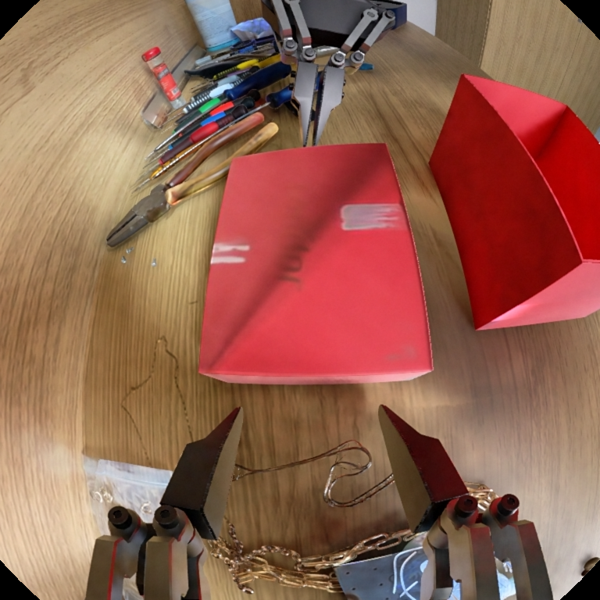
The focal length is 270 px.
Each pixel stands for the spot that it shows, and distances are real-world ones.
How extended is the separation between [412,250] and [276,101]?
206 mm

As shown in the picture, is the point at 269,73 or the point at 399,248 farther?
the point at 269,73

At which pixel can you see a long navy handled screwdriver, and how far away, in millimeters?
(279,97), 209 millimeters

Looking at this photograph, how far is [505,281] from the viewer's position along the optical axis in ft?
0.327

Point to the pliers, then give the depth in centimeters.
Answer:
(119, 233), 18.9 centimeters

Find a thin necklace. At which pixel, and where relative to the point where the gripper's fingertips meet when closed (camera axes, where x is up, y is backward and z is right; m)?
(363, 469), offset (-0.032, 0.004, 0.025)

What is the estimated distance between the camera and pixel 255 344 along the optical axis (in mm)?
108

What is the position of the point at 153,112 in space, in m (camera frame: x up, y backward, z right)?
(0.237, -0.255, -0.186)

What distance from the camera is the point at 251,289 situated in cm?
11.7

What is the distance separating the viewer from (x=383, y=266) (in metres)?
0.111

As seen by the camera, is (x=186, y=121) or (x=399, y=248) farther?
(x=186, y=121)

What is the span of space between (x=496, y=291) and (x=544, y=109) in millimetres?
142

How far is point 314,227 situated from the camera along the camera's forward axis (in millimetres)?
123

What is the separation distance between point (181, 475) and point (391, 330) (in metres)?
0.089

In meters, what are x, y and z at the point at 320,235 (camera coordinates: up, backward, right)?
(0.029, -0.121, 0.009)

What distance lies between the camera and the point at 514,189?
0.281 feet

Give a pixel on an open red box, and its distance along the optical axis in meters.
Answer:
(515, 190), 0.085 meters

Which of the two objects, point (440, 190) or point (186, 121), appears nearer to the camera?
point (440, 190)

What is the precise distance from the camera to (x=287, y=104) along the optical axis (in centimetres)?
22.2

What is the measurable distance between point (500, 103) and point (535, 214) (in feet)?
0.332

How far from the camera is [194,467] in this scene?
6.9cm
